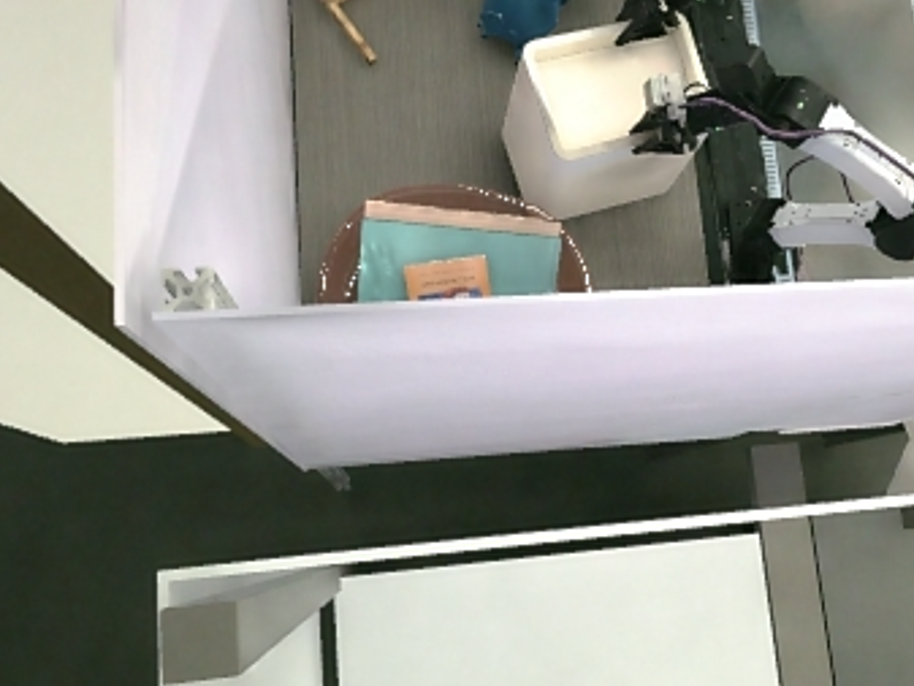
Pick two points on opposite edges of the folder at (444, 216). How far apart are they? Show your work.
Actual span ≈ 30.4 cm
Edge pixels: (366, 209), (561, 227)
Apparent span = √((561 - 366)² + (227 - 209)²) = 196 px
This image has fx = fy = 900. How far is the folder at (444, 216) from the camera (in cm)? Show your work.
Distance = focal length · actual span / apparent span = 900 · 30.4 / 196 = 139.6 cm
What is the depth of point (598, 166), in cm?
138.8
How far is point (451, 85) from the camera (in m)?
1.604
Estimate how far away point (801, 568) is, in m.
1.547
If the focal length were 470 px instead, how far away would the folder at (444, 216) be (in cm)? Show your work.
Distance = focal length · actual span / apparent span = 470 · 30.4 / 196 = 72.9 cm
